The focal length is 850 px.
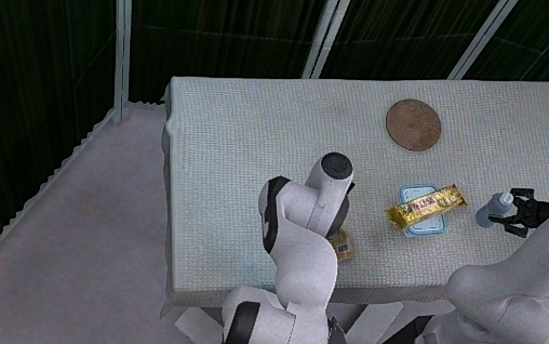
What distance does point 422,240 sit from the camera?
2.311 m

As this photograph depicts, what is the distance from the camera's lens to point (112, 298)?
9.318 ft

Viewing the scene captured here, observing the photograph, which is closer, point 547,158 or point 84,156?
point 547,158

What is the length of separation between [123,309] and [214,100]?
2.842ft

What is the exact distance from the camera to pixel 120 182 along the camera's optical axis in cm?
300.4

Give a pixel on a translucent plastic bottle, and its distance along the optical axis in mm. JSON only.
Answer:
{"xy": [480, 216], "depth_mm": 2312}

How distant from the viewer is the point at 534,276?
5.772 ft

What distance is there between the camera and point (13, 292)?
2.795 meters

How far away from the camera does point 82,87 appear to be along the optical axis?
259.4 centimetres

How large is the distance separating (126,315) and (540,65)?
1574mm

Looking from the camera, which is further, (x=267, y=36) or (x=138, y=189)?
(x=138, y=189)

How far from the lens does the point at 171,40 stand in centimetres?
263.1

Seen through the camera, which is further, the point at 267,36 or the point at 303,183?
the point at 267,36

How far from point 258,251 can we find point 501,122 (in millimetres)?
831

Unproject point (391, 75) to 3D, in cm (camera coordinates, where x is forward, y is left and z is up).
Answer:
(290.6, -39.8, 32.8)

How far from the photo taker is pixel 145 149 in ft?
10.065

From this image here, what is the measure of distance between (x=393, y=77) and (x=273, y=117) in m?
0.687

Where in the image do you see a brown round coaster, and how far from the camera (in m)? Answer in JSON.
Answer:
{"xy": [409, 128], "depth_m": 2.434}

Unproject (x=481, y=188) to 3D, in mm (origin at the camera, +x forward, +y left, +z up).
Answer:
(2402, -579, -47)

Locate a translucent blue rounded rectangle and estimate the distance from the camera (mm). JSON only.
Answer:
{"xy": [432, 224], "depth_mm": 2271}
